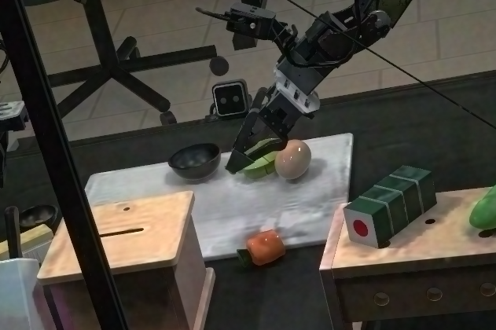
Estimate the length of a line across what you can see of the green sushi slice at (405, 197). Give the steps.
Real span ≈ 5.0 cm
Edge pixels: (386, 176), (421, 214)
Apparent span = √((421 - 386)² + (214 - 176)²) = 52 px
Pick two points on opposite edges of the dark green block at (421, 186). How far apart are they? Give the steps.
Real span ≈ 4.9 cm
Edge pixels: (403, 165), (436, 204)
Apparent span = √((436 - 403)² + (204 - 165)²) = 51 px
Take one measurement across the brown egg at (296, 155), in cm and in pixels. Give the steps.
Real span ≈ 5.3 cm
Edge pixels: (278, 174), (307, 145)
Apparent span = √((307 - 278)² + (174 - 145)²) = 41 px
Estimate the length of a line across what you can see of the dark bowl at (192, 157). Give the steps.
Real span ≈ 6.9 cm
Edge pixels: (167, 161), (219, 161)
Apparent span = 219 - 167 = 52 px
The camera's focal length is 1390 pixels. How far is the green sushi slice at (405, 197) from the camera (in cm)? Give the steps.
Distance from the camera = focal length · real span / apparent span = 1390 · 5.0 / 52 = 133.7 cm
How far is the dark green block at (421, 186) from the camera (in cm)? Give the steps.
Distance from the camera = focal length · real span / apparent span = 1390 · 4.9 / 51 = 133.5 cm
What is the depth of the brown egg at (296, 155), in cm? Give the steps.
Distance from the camera = focal length · real span / apparent span = 1390 · 5.3 / 41 = 179.7 cm
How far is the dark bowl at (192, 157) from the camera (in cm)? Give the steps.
Distance from the camera = focal length · real span / apparent span = 1390 · 6.9 / 52 = 184.4 cm
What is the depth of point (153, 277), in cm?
143.0
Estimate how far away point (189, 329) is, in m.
1.461
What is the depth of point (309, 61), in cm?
151.3
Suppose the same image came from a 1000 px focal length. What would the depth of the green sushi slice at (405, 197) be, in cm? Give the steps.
Distance from the camera = focal length · real span / apparent span = 1000 · 5.0 / 52 = 96.2 cm
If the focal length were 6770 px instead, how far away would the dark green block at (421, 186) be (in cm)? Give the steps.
Distance from the camera = focal length · real span / apparent span = 6770 · 4.9 / 51 = 650.5 cm
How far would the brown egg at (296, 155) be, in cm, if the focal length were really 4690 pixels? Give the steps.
Distance from the camera = focal length · real span / apparent span = 4690 · 5.3 / 41 = 606.3 cm
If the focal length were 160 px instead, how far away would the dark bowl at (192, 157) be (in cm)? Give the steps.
Distance from the camera = focal length · real span / apparent span = 160 · 6.9 / 52 = 21.2 cm
